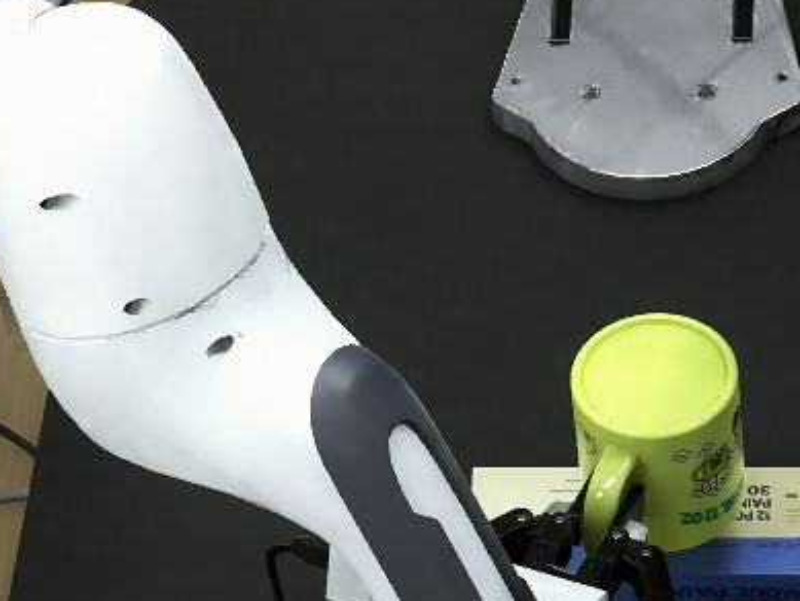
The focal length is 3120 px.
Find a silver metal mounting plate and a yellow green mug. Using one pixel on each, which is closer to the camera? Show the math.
Silver metal mounting plate: pixel (685, 93), depth ≈ 191.4 cm
Yellow green mug: pixel (628, 400), depth ≈ 159.2 cm
Compare the depths: 159.2 < 191.4
Closer: yellow green mug
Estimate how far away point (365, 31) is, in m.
2.026
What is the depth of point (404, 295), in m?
1.880
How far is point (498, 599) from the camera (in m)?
1.290
